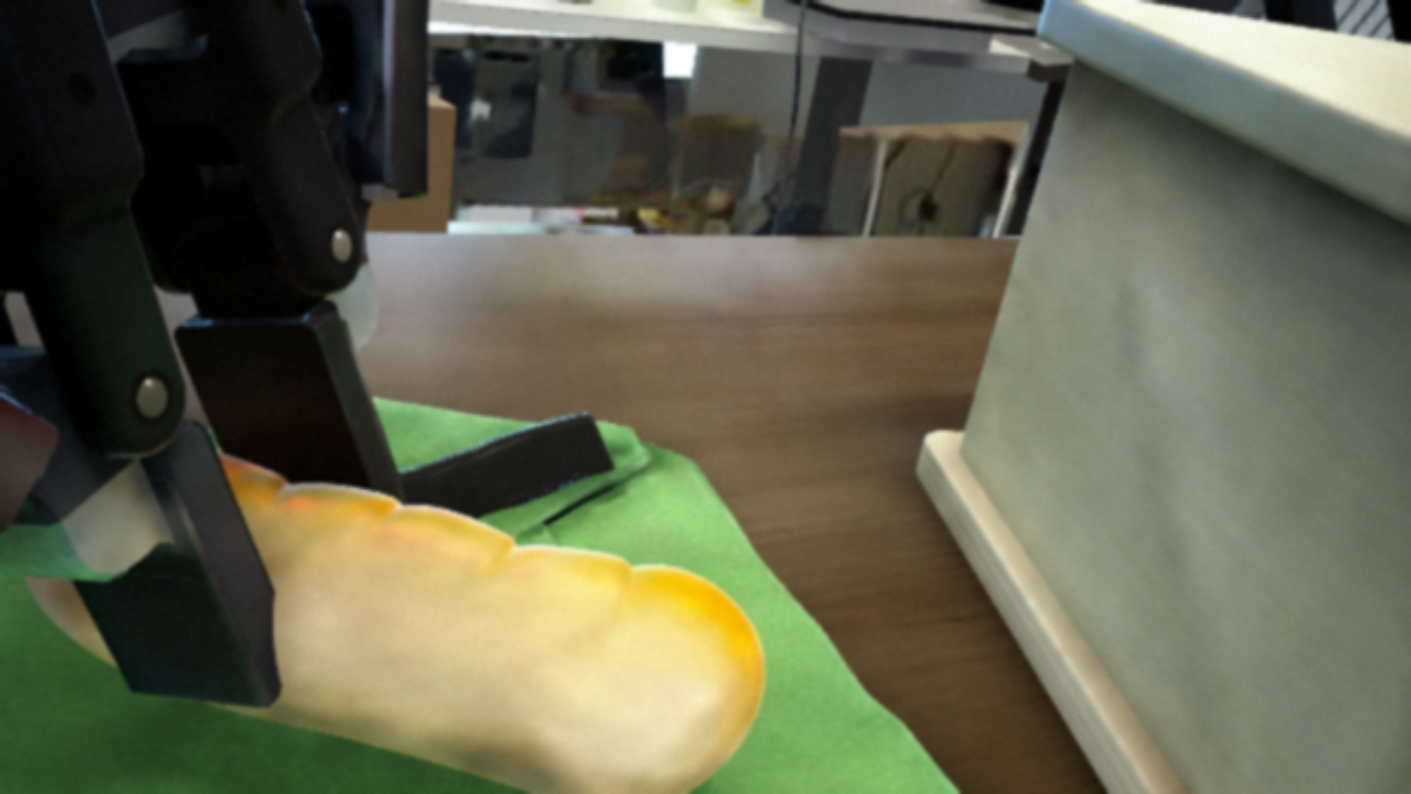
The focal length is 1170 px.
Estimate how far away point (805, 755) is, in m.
0.178
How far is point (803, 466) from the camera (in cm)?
27.3
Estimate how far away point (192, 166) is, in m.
0.150
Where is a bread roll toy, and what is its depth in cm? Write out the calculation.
Pixel: (532, 664)
Edge pixels: (276, 596), (754, 718)
Apparent size = √((754 - 276)² + (718 - 596)²) = 493 px
Real size ≈ 5.9 cm
Distance from the camera = focal length · real size / apparent size = 1170 · 5.9 / 493 = 14.0 cm
